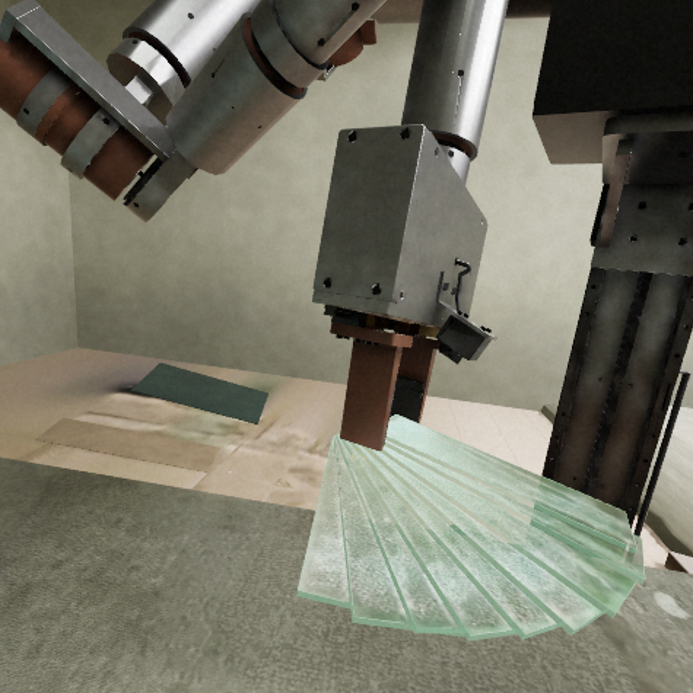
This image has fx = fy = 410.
depth of the green glass fan located at (559, 562)
Round it. -> Approx. 17 cm.
the depth at the surface at (191, 444)? Round it. -> Approx. 203 cm.
I need to know which of the surface at (181, 9) and the surface at (571, 442) is farther from the camera. -> The surface at (571, 442).
Identify whichever of the surface at (635, 95) and the surface at (635, 180) lies farther from the camera. -> The surface at (635, 180).
